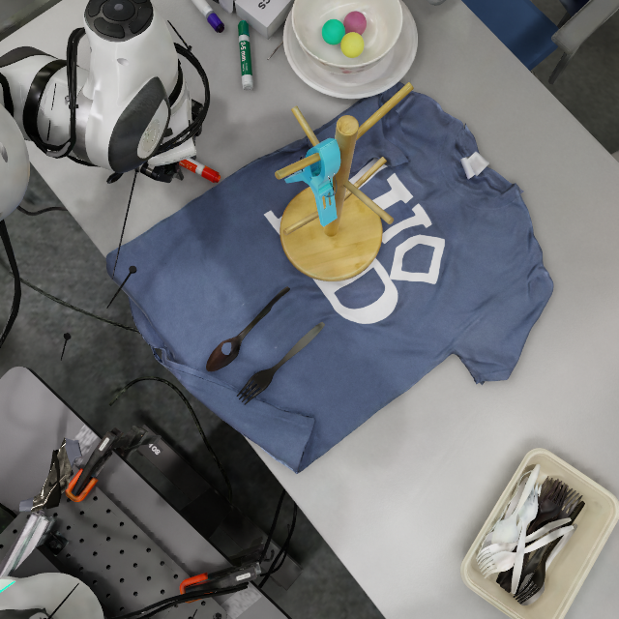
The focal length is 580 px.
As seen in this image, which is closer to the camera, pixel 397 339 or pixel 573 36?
pixel 397 339

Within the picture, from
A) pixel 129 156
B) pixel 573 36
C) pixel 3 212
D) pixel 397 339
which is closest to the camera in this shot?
pixel 3 212

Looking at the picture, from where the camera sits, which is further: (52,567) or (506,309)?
(506,309)

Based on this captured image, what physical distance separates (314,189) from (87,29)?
28.5cm

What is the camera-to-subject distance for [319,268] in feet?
2.981

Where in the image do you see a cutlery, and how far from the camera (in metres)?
(541, 571), 0.823 metres

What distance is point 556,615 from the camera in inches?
31.19

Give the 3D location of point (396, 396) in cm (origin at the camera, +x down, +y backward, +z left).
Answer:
(13.2, -88.0, -13.2)

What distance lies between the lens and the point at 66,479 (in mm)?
637

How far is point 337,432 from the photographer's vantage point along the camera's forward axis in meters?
0.875

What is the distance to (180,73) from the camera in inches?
27.27

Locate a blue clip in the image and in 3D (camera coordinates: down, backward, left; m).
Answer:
[323,166], at (-0.153, -0.619, -0.015)

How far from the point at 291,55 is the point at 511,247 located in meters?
0.482

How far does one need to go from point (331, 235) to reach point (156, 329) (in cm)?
31.1

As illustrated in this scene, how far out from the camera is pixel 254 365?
889 millimetres

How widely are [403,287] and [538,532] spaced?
409mm

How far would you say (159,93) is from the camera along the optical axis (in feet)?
2.068

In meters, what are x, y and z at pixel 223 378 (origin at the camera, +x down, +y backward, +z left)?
(0.106, -0.887, 0.132)

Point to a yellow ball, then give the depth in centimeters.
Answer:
[354,49], 94.7 centimeters

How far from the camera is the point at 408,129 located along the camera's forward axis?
96.0 cm

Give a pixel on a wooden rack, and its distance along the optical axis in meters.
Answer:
(310, 241), 0.917 meters

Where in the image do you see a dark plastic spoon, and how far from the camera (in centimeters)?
[213,361], 88.5 centimeters
